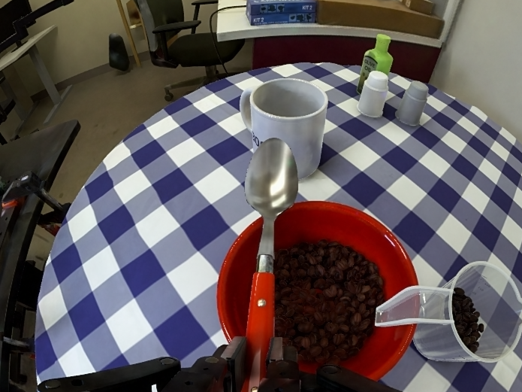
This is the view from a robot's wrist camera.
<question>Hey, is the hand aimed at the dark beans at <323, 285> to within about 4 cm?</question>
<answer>no</answer>
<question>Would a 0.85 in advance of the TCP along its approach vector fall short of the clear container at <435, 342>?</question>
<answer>yes</answer>
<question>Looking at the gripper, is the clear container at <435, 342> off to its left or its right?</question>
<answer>Pretty sure it's right.</answer>
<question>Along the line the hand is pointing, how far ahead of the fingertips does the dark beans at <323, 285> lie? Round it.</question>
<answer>4 in forward.</answer>
